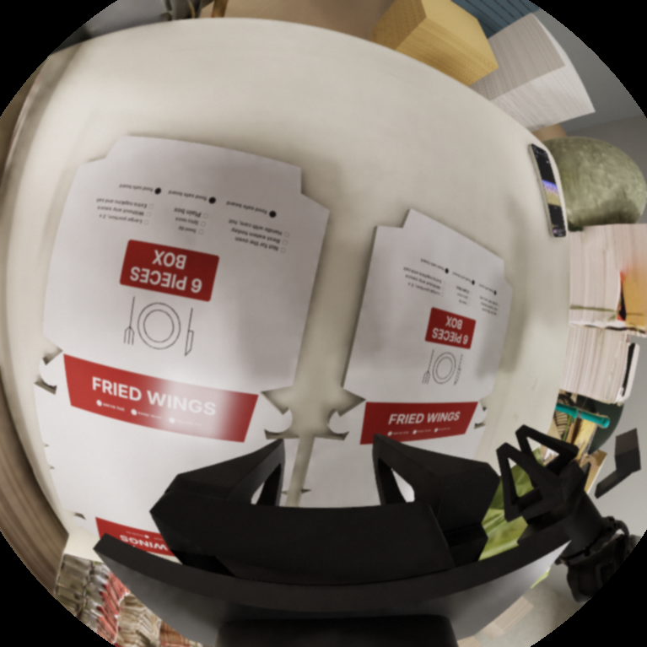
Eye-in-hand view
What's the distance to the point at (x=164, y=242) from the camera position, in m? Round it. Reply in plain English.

Seen from the camera, the point at (x=164, y=242) lies at a depth of 0.15 m.

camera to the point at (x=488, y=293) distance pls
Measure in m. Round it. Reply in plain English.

The photo places the point at (x=488, y=293) at a depth of 0.25 m.

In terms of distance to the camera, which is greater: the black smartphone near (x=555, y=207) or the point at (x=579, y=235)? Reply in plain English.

Of the black smartphone near (x=555, y=207) and the point at (x=579, y=235), the more remote from the camera is the point at (x=579, y=235).

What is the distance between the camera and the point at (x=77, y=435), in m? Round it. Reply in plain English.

The point at (x=77, y=435) has a depth from the camera of 0.13 m.

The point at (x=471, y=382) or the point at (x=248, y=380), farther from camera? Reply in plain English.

Of the point at (x=471, y=382) and the point at (x=248, y=380), the one with the larger depth is the point at (x=471, y=382).

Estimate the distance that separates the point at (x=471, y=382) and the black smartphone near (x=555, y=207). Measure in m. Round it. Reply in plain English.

The vector from the point at (x=471, y=382) to the black smartphone near (x=555, y=207) has a length of 0.35 m.

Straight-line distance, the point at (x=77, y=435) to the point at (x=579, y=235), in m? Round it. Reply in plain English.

Measured point to point, the point at (x=77, y=435) and the point at (x=579, y=235) are 1.36 m apart.

